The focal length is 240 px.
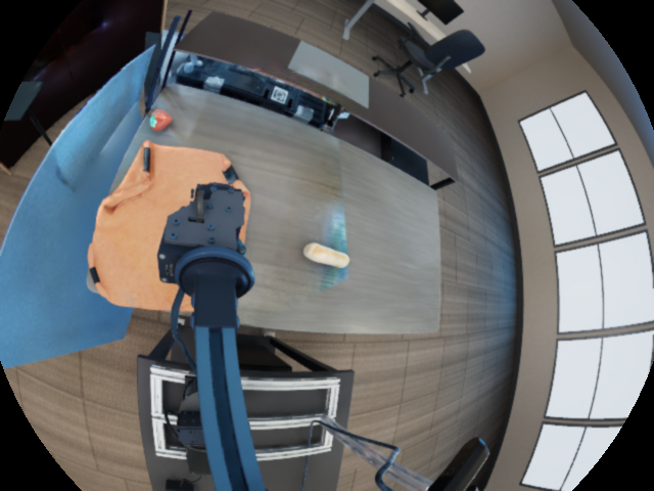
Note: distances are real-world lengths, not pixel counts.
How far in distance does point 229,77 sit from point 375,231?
49.4cm

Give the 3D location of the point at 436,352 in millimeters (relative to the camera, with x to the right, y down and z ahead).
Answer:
(922, 896, 1722)

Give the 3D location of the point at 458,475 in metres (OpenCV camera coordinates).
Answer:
(0.118, 0.207, 0.119)

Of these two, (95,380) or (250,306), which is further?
(95,380)

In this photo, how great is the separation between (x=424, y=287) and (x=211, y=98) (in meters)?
0.706

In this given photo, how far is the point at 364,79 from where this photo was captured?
0.522 m

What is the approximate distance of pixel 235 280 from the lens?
0.129m

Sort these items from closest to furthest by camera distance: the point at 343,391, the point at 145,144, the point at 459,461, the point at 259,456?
the point at 459,461
the point at 145,144
the point at 259,456
the point at 343,391

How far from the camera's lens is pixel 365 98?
0.501 metres

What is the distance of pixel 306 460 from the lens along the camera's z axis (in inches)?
15.36

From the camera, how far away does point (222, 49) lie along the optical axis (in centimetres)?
33.1

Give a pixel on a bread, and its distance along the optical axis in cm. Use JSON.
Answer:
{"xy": [329, 254], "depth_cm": 44.4}

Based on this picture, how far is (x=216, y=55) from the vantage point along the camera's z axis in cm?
32.3

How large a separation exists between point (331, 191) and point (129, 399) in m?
1.274

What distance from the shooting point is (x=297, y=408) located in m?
0.426

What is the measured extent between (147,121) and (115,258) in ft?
0.881

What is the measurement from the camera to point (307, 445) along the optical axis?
40.1 cm

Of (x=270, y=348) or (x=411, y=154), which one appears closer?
(x=411, y=154)
